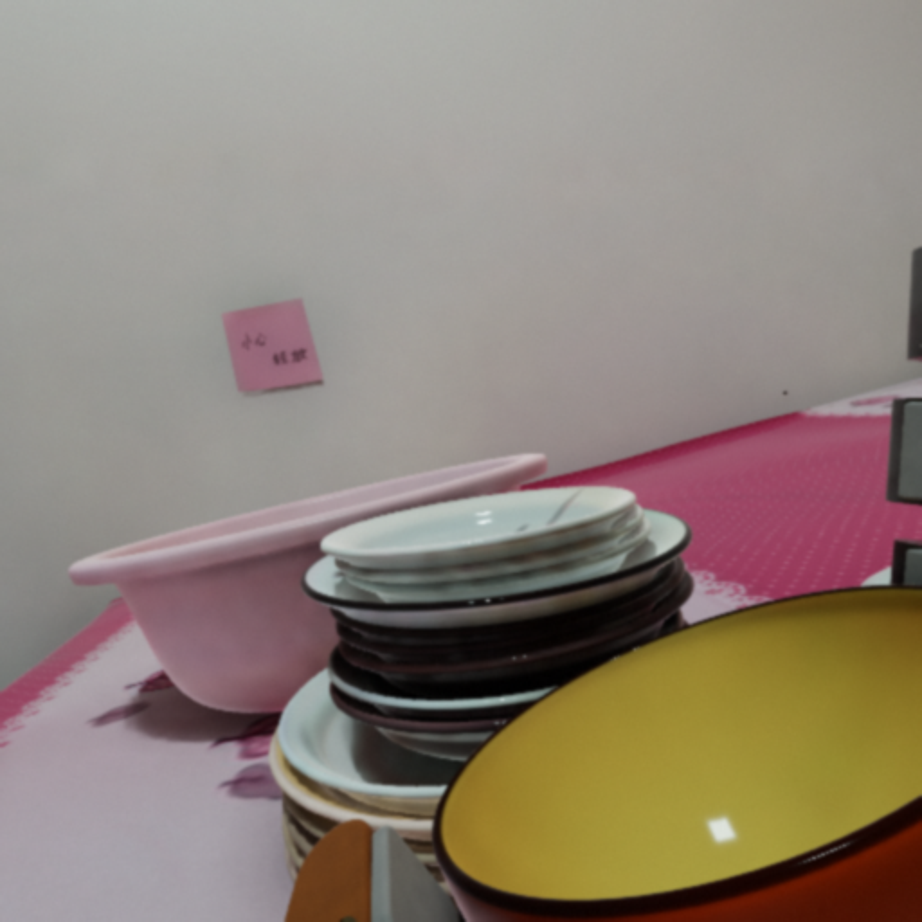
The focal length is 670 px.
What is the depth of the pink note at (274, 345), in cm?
111.1
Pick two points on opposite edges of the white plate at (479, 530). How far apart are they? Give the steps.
Real span: about 12.0 cm
Edges: (327, 554), (635, 503)
Span in the image = sqrt((635 - 327)^2 + (554 - 503)^2) = 312 px
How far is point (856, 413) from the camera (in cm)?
122.6
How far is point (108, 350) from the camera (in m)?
1.11
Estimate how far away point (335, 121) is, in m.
1.17
